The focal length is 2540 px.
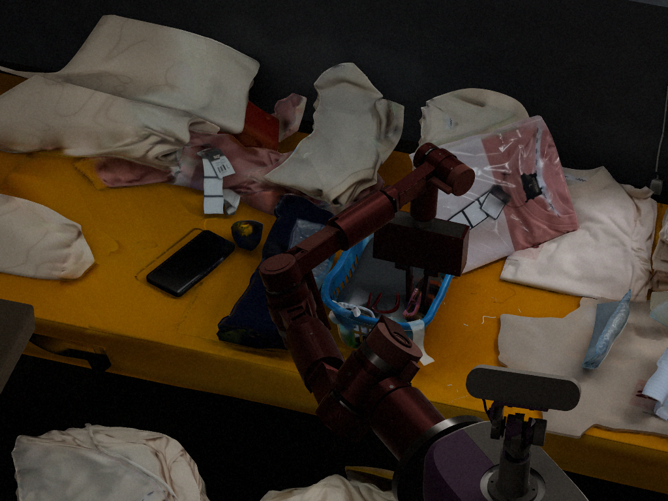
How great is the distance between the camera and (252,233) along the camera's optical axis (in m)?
4.67

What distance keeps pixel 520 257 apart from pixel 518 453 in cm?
124.2

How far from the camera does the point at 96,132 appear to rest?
486.9 cm

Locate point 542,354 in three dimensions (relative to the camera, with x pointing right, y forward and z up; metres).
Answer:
(0.369, 4.498, -0.184)

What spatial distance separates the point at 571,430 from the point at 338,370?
651mm

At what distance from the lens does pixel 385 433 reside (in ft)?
12.33

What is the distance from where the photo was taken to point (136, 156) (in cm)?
486.3

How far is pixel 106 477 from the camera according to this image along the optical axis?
4.42 m

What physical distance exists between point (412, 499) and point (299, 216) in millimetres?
1064

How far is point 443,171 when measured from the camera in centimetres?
428.8

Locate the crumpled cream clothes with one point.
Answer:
[151,137]

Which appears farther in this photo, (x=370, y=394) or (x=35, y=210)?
(x=35, y=210)

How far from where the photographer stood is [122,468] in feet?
14.52

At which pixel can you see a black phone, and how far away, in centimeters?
[174, 268], 465.3 centimeters

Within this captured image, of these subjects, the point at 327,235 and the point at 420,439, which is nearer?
the point at 420,439

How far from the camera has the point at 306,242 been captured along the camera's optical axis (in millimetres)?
4196

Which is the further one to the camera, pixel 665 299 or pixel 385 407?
pixel 665 299

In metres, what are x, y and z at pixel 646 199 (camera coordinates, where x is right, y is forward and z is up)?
(0.592, 4.810, 0.096)

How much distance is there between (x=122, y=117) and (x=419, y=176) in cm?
81.0
